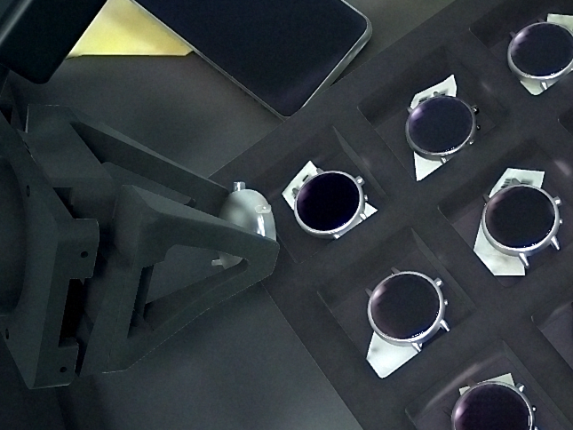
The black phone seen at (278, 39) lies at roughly 567mm from the camera.
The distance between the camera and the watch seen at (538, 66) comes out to 500mm.
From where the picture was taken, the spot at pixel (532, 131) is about 464mm away.
